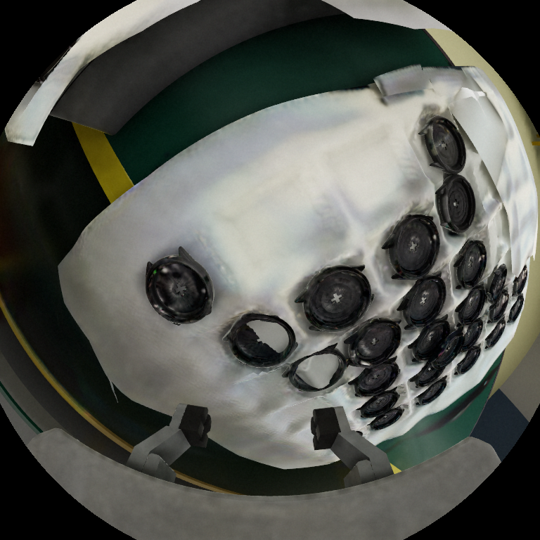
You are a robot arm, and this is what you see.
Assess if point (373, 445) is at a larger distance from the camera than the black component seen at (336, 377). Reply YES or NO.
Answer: NO
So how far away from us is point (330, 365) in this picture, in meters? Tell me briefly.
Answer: Point (330, 365) sits 0.148 meters from the camera.
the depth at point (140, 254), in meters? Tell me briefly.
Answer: Point (140, 254) appears at a camera distance of 0.112 meters.
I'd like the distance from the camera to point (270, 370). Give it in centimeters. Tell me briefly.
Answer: Along the camera's viewing axis, point (270, 370) is 14.3 centimeters out.
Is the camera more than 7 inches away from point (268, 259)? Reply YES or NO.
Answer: NO
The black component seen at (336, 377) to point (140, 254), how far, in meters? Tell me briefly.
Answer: The 3D distance between the black component seen at (336, 377) and point (140, 254) comes to 0.170 meters.
